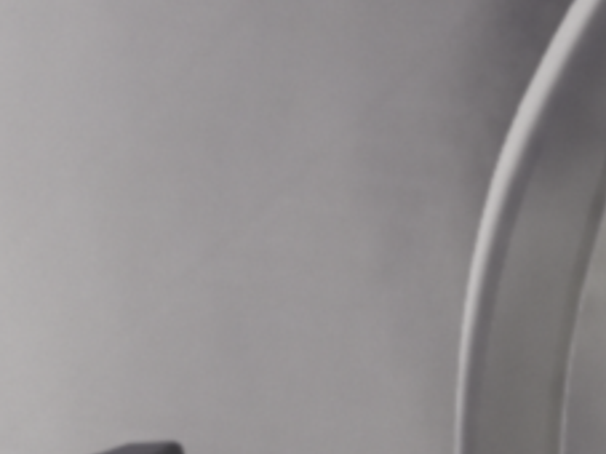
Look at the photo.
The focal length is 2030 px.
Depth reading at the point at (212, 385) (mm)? roughly 211 millimeters
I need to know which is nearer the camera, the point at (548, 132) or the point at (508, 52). the point at (548, 132)
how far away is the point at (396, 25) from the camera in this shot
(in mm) roughly 198 millimeters
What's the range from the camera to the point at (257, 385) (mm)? roughly 211 millimeters
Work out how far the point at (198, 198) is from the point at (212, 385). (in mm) roughly 20 millimeters
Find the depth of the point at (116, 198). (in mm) roughly 205 millimeters
